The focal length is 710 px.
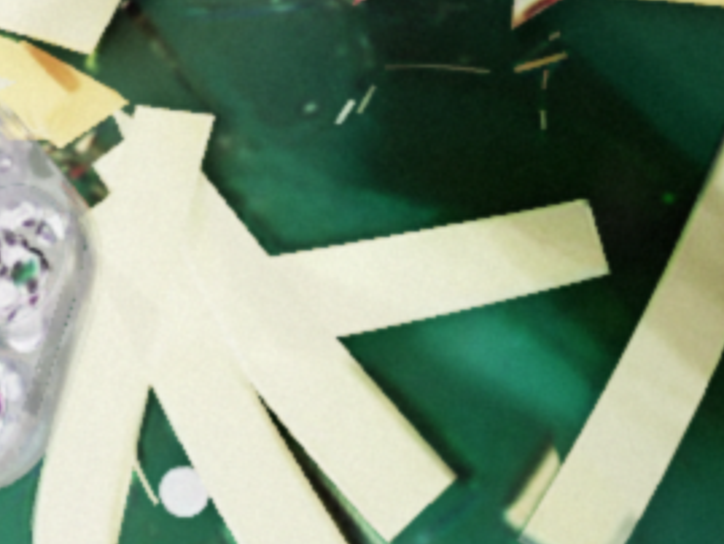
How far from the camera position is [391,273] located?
0.142 meters

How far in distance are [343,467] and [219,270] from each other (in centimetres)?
4.7

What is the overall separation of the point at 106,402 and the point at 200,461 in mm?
25

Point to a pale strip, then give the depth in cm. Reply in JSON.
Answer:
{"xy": [275, 356], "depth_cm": 13.9}

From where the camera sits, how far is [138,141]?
15.6 centimetres

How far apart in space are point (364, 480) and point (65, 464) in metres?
0.063

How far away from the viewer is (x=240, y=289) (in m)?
0.143

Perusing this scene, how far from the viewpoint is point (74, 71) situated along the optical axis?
0.169 metres

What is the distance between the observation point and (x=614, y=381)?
0.427ft

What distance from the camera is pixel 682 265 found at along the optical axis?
13.5 centimetres

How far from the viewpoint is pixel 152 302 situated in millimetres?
145

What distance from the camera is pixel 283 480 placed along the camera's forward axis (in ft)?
0.428

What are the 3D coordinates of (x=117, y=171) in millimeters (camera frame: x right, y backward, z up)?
(-56, -155, 22)

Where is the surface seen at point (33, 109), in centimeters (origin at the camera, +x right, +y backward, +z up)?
(-8.4, -16.3, 3.9)

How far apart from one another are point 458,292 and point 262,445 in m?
0.048
